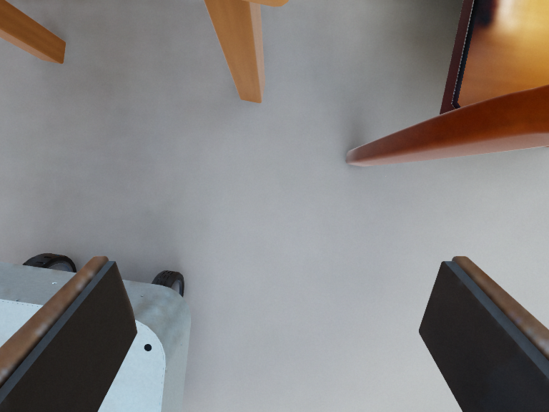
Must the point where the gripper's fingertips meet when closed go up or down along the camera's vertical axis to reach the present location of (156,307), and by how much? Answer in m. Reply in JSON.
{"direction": "down", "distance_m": 0.153}

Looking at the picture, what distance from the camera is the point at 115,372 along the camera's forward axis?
0.246 feet

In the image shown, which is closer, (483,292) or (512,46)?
(483,292)

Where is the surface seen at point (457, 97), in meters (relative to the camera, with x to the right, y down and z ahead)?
(0.232, -0.138, 0.357)

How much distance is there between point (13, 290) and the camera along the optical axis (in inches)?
18.29

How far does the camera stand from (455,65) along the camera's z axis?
1.371 ft

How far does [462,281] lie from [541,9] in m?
0.48

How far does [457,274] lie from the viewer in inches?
2.79

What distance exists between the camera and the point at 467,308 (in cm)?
6.6

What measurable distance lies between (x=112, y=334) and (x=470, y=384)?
0.09 meters

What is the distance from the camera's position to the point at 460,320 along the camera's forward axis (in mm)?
69

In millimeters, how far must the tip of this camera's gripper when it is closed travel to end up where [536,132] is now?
315

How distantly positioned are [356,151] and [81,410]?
0.69 meters

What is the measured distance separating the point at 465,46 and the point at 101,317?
0.46 m

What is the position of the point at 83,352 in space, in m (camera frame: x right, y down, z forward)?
(-0.043, 0.033, 0.062)

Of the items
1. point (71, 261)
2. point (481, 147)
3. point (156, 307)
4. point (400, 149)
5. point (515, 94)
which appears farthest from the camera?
point (71, 261)

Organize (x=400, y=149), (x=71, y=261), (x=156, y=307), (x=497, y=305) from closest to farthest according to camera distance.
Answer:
(x=497, y=305), (x=400, y=149), (x=156, y=307), (x=71, y=261)

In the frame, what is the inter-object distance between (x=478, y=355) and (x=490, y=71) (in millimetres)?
422

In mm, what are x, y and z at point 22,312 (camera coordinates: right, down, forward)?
(-398, 167, 435)

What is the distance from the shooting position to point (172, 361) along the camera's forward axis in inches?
18.96

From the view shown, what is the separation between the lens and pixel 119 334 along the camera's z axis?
7.7 cm

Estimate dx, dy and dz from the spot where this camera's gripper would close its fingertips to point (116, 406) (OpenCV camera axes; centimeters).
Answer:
(-25.7, 29.8, 36.7)

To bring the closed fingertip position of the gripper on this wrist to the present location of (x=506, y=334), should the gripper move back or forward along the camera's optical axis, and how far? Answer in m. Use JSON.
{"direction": "back", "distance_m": 0.027}

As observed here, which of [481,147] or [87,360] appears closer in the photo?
[87,360]

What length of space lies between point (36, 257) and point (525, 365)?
87.3 cm

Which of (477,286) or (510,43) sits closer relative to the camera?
(477,286)

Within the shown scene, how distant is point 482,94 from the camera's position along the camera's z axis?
1.170 ft
